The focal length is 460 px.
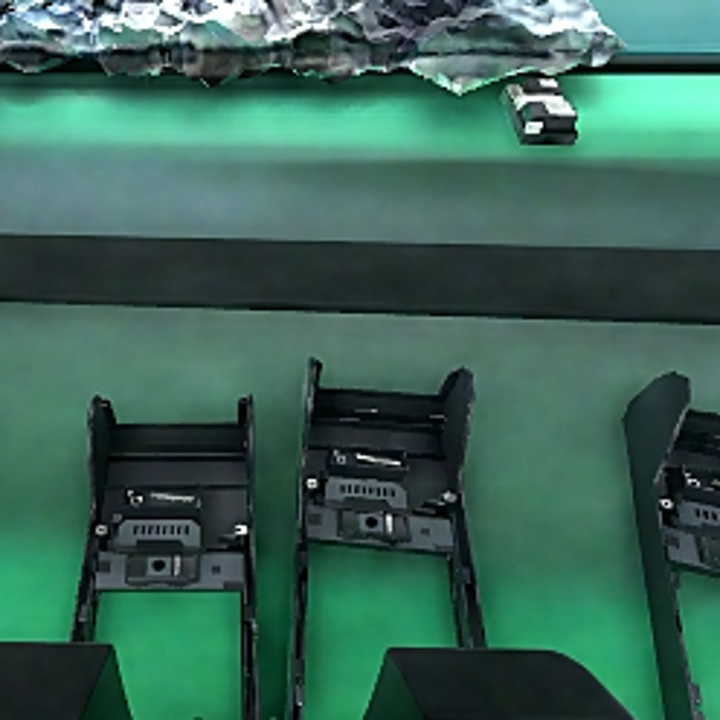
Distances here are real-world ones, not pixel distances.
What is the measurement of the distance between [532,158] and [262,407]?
0.325 meters

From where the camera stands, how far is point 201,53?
45.8 centimetres

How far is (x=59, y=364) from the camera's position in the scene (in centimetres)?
23.0

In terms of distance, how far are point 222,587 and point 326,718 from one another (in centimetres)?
6.1

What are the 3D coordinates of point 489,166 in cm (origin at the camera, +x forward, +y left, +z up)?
(45.5, -7.3, 12.3)

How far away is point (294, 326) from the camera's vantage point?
11.32 inches

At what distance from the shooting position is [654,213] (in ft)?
1.429

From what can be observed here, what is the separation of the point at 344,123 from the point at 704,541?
39.9cm

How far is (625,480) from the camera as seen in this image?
0.832ft

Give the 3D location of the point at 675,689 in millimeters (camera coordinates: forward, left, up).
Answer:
(177, -105, -121)

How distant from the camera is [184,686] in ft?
0.434

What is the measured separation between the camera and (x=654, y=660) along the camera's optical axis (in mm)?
191

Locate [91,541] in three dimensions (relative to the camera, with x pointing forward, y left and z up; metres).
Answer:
(0.154, 0.110, -0.073)

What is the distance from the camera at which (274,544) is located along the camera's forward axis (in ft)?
0.605

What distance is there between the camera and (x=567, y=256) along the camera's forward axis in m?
0.369

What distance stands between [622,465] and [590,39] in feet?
1.313
